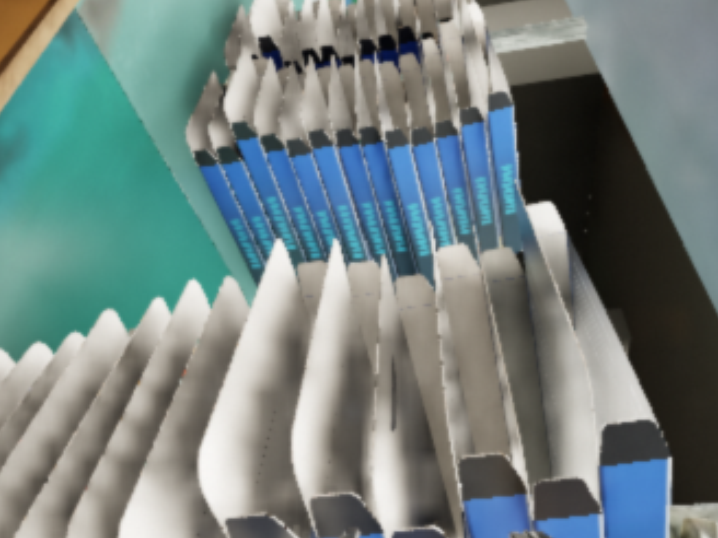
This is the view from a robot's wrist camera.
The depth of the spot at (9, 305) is 22.7 centimeters.
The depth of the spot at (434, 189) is 41.2 centimeters.
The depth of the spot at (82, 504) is 13.2 centimeters.
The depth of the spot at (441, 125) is 36.5 centimeters.
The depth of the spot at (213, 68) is 45.1 centimeters.
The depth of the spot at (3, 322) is 22.3 centimeters.
